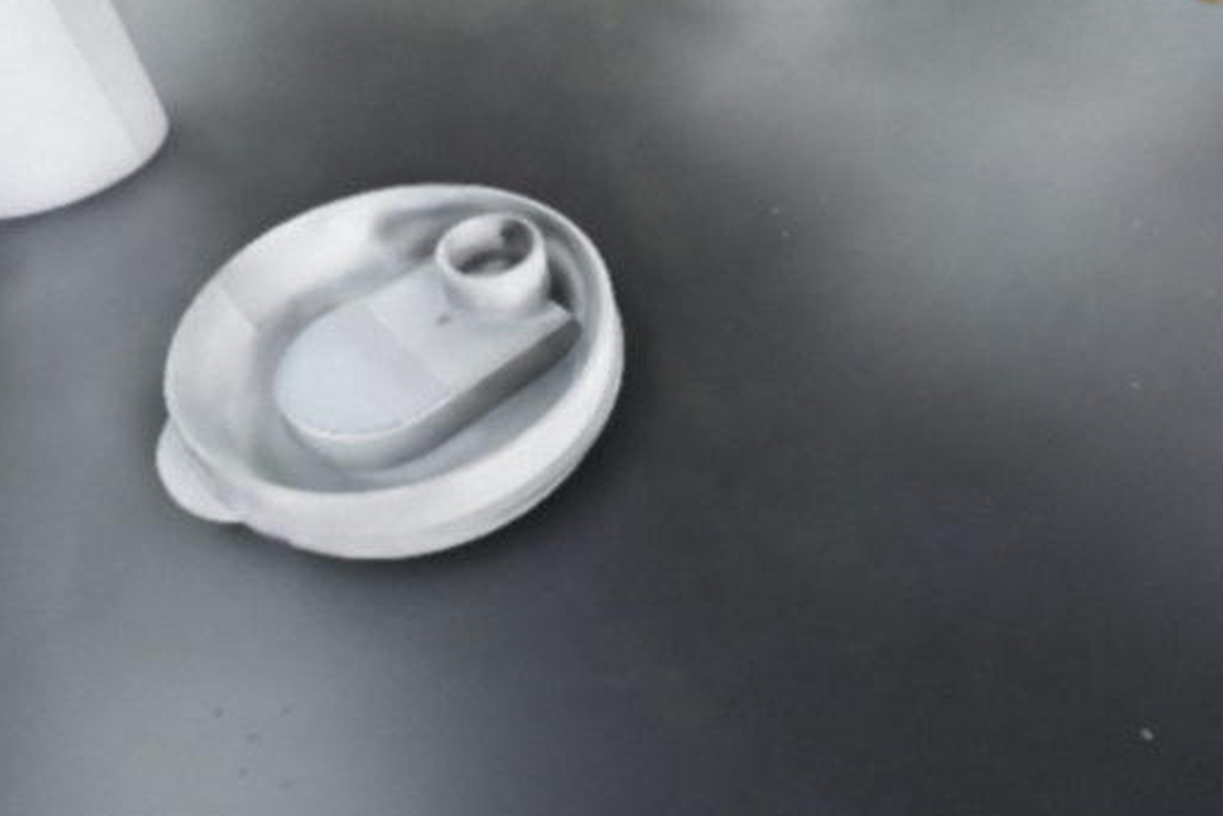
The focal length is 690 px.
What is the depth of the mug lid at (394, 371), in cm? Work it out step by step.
True size ≈ 8.6 cm
Endpoints: (166, 371), (621, 371)
Apparent size = 621 - 166 = 455 px
Distance = focal length × true size / apparent size = 690 × 8.6 / 455 = 13.0 cm
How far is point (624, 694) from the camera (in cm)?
10.3
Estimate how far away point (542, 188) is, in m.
0.19
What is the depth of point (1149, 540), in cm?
11.0
